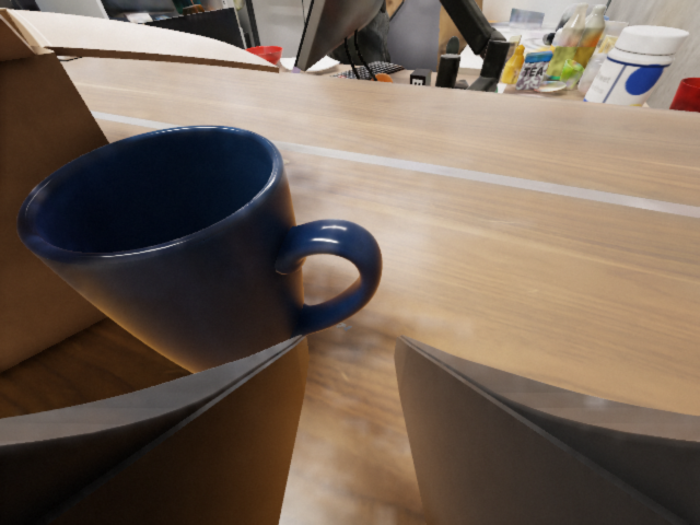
| d(the wipes canister near column 643, row 70, the spot at pixel column 347, row 325) (cm) | 80 |
| camera-to-yellow bottle near column 513, row 77 distance (cm) | 97 |
| measured depth of the wipes canister near column 643, row 70 (cm) | 57 |
| 3D distance between the spot at pixel column 380, row 118 and the spot at pixel column 238, row 331 (cm) | 37 |
| the dark blue cup near column 207, row 208 camera distance (cm) | 16 |
| the spot at pixel column 401, row 438 depth value (cm) | 14 |
| the spot at pixel column 347, row 325 camera distance (cm) | 18 |
